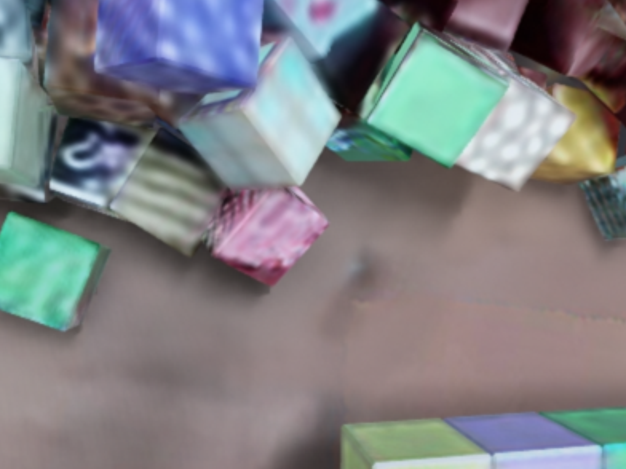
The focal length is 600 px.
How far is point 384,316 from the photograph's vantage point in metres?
0.161

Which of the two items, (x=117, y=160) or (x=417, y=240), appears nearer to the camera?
(x=117, y=160)

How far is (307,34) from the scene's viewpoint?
0.364 ft

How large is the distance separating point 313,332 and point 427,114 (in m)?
0.066

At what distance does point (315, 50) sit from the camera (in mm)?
113

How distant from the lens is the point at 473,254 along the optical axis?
0.551ft

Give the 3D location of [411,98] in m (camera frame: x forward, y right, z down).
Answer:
(0.118, 0.019, -0.027)

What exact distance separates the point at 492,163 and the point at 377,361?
0.203 ft

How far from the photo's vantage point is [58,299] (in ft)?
0.414

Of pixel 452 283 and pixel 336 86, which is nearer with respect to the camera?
pixel 336 86

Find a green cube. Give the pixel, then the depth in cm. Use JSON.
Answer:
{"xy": [51, 265], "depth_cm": 12.6}

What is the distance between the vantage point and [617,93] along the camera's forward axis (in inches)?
5.86

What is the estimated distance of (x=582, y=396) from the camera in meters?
0.172

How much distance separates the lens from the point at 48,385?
5.63 inches

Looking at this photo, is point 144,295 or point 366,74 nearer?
point 366,74

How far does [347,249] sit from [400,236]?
0.050 ft

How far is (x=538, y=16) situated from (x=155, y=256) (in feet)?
0.351

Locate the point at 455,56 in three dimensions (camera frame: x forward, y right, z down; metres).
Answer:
(0.114, 0.027, -0.033)
